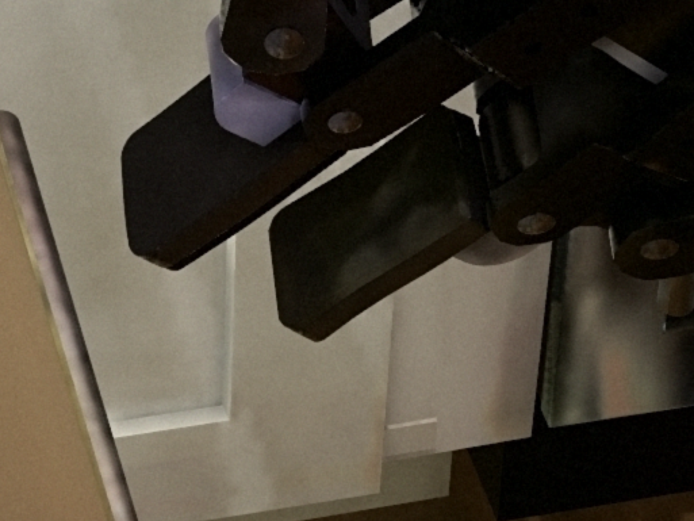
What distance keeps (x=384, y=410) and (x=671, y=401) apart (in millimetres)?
155

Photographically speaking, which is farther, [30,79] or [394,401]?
[394,401]

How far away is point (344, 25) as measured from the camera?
0.458 meters

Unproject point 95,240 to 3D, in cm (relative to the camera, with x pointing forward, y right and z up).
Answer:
(132.0, -9.5, 0.8)

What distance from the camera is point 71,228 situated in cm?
131.3

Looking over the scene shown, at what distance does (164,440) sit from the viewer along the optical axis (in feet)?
4.567

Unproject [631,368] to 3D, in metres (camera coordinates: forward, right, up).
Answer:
(1.486, 0.120, -0.046)

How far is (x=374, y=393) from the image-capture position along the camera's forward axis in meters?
1.405

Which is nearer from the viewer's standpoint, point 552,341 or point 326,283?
point 326,283

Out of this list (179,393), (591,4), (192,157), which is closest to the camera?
(591,4)

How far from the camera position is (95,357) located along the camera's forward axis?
1362 mm

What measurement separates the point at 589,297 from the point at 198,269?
189 millimetres

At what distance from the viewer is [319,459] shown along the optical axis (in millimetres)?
1423

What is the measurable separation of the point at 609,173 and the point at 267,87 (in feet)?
0.161

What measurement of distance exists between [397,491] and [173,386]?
0.786ft

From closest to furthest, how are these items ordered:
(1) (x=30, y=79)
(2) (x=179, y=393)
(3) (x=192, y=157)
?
(3) (x=192, y=157)
(1) (x=30, y=79)
(2) (x=179, y=393)

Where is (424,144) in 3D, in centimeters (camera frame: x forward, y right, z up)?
(50.0, 1.1, 1.7)

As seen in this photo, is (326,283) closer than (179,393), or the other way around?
(326,283)

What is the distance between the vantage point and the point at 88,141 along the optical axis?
1286 millimetres

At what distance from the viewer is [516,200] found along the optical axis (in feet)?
1.582

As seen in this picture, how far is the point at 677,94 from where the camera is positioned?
18.18 inches

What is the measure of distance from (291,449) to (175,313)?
0.092 meters

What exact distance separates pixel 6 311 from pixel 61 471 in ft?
0.078
